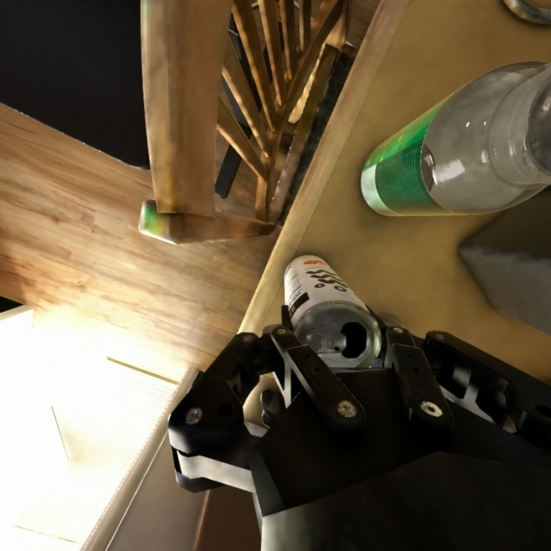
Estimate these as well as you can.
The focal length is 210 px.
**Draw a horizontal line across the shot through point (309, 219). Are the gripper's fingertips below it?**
Yes.

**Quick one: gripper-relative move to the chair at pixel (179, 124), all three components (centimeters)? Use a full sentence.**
Relative to the jaws and in their own frame, the chair at pixel (179, 124) is 10.2 centimeters left, 13.5 centimeters up and 1.0 centimeters forward.

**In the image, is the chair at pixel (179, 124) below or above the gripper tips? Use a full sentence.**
The chair at pixel (179, 124) appears above the gripper tips in the image.

